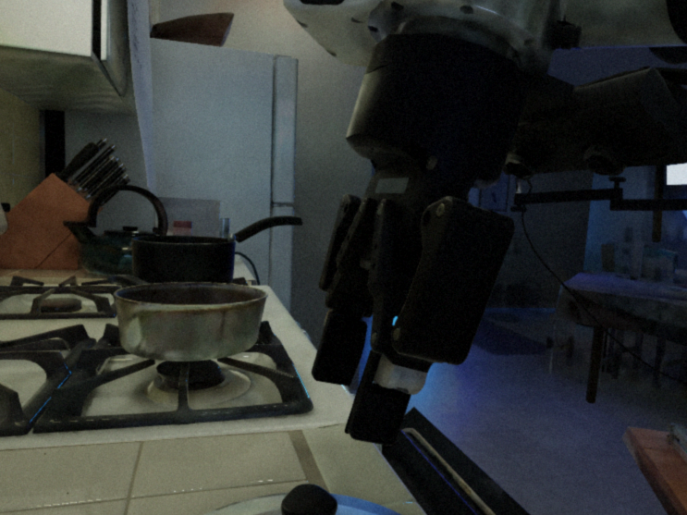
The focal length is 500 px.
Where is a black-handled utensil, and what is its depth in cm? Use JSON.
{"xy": [74, 164], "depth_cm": 110.9}
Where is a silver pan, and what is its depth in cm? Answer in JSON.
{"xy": [161, 324], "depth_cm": 47.4}
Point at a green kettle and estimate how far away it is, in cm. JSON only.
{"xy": [117, 251], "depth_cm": 105.3}
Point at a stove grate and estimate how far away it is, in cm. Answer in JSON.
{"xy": [2, 396], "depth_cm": 40.3}
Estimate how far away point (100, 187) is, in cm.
113.7
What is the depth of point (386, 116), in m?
0.207
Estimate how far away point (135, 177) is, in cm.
171.0
